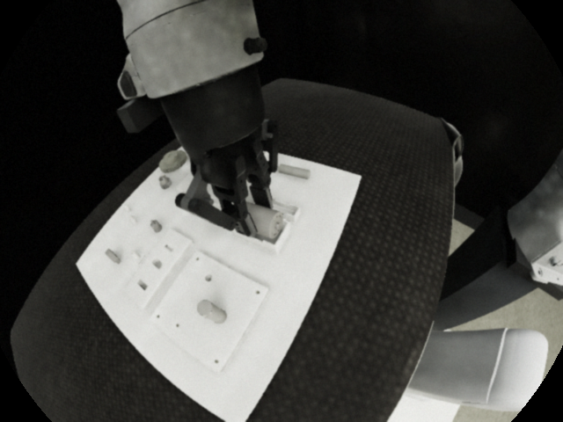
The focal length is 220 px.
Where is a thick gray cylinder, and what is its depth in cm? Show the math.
Position in the image: (264, 222)
Edges: (258, 233), (266, 207)
Apparent size = sqrt((266 - 258)^2 + (233 - 207)^2) = 27 px
Real size ≈ 3.1 cm
Distance = focal length * real size / apparent size = 220 * 3.1 / 27 = 25.3 cm
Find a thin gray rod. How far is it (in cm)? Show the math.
Position in the image: (299, 171)
Edges: (278, 168), (310, 175)
Apparent size = sqrt((310 - 278)^2 + (175 - 168)^2) = 33 px
Real size ≈ 5.2 cm
Distance = focal length * real size / apparent size = 220 * 5.2 / 33 = 34.7 cm
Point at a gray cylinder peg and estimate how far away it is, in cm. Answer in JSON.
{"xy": [206, 311], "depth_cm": 17.3}
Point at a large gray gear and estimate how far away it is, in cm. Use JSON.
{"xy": [173, 161], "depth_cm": 38.2}
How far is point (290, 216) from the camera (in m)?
0.28
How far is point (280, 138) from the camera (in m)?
0.43
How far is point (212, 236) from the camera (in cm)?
28.2
